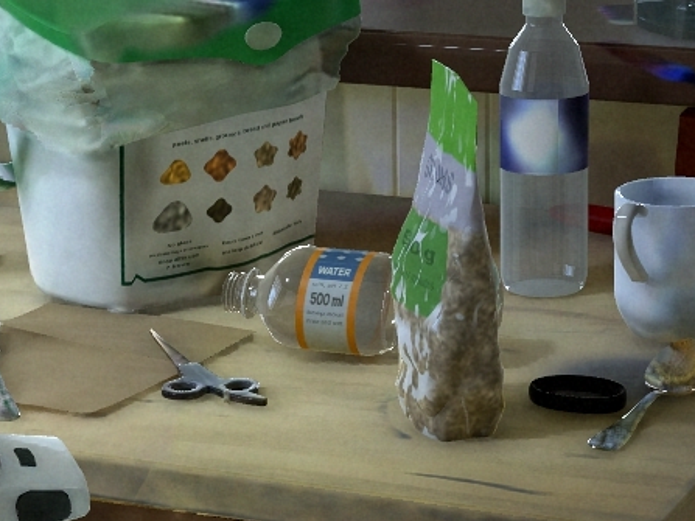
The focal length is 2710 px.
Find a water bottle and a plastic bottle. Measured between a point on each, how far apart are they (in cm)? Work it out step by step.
Water bottle: at (549, 59), depth: about 187.3 cm
Plastic bottle: at (296, 296), depth: about 177.8 cm
Gap in the image plane: about 24.4 cm
Depth gap = 187.3 - 177.8 = 9.5 cm
Straight-line distance = sqrt(gap in the image plane^2 + depth gap^2) = sqrt(24.4^2 + 9.5^2) = 26.2 cm
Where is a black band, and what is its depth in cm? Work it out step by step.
Location: (611, 400)
Edge pixels: (528, 394), (627, 394)
Apparent size = 627 - 528 = 99 px
Actual size: about 6.1 cm
Distance from the camera = focal length * actual size / apparent size = 2710 * 6.1 / 99 = 167.0 cm
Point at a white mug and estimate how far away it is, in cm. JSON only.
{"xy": [672, 274], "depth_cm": 178.2}
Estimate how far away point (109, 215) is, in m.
1.883
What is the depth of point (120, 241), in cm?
188.8
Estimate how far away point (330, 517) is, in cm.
156.9
